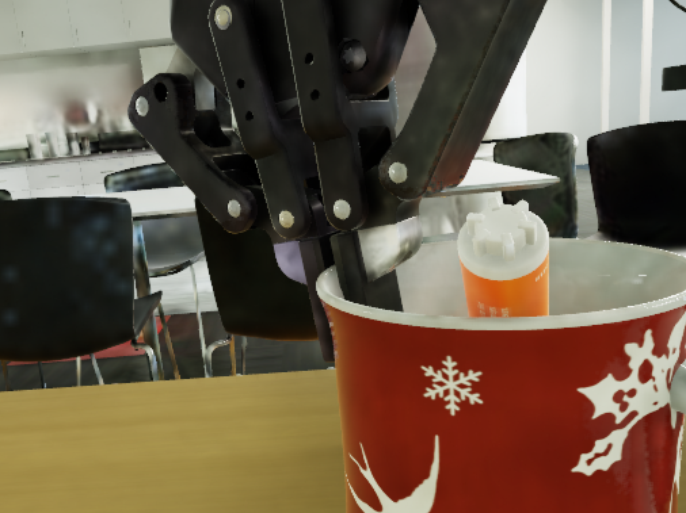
Tell me how far into the scene the orange marker seen at (506, 284) sits, measured from the camera. 121 millimeters
Of the chair seen at (7, 307) and point (564, 452), which sits deeper in the scene? the chair seen at (7, 307)
What distance is point (294, 394) from the camera at? 402 millimeters
Range to point (311, 244)? 187 millimeters
Find out if point (522, 496) is farther than 330 millimeters from the camera
Yes or no? no
What distance is point (364, 49) from the camera at? 168 millimeters
which is nearer, point (206, 512) or point (255, 249) point (206, 512)
Determine the distance from the orange marker seen at (506, 284) to point (206, 512). 211 millimeters
